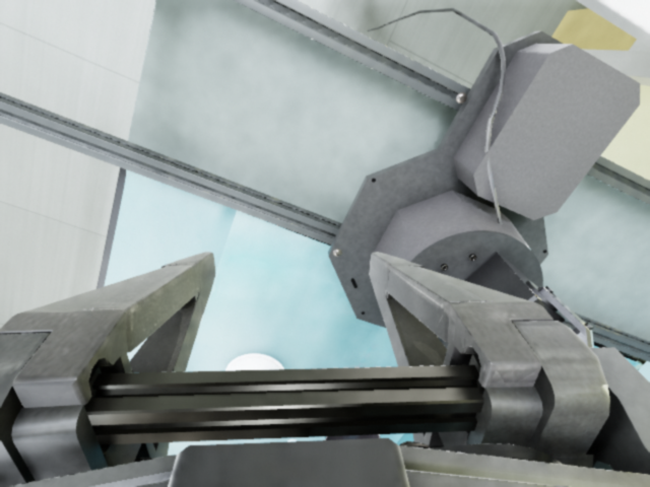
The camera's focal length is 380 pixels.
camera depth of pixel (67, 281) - 1290 millimetres.
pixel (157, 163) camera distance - 350 millimetres.
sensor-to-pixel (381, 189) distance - 341 millimetres.
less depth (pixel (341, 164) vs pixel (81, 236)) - Pixel (341, 164).
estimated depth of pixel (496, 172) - 291 millimetres.
